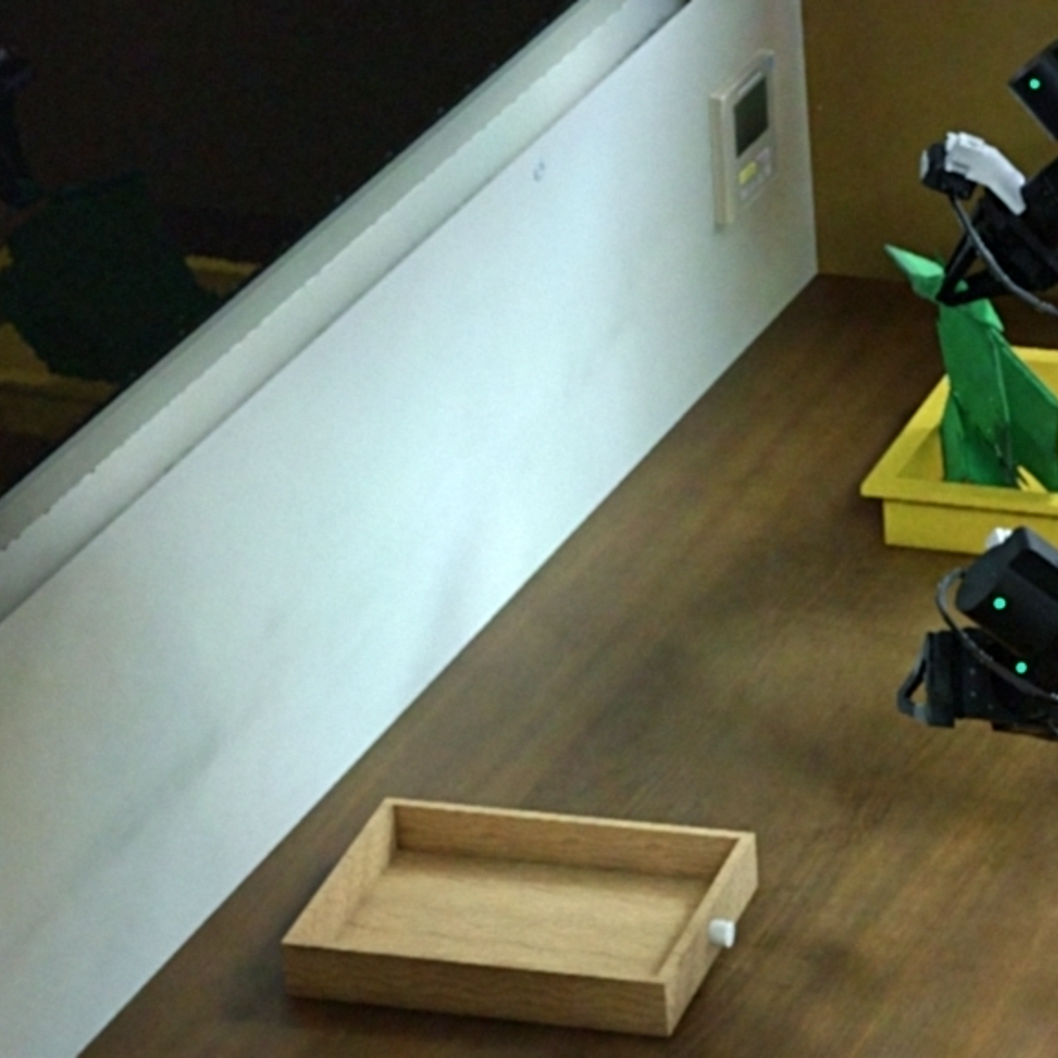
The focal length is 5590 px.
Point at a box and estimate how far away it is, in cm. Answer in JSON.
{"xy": [585, 939], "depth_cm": 399.7}
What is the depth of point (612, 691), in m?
4.356
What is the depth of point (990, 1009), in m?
3.880
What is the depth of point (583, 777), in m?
4.230
